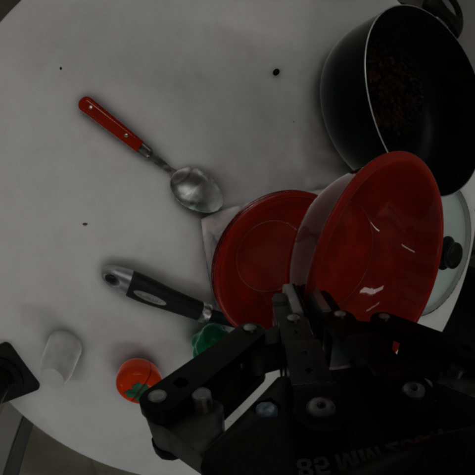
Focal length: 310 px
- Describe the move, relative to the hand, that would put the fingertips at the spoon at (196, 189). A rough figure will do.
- 3 in left, 2 in up, 7 in forward
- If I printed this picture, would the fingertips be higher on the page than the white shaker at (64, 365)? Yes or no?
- yes
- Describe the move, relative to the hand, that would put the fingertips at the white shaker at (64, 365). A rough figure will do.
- 9 in left, 5 in down, 3 in forward
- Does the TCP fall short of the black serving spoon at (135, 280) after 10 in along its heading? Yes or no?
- no
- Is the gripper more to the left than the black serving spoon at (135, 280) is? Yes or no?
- no
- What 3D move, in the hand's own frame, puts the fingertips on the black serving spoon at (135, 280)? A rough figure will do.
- 6 in left, 2 in down, 5 in forward
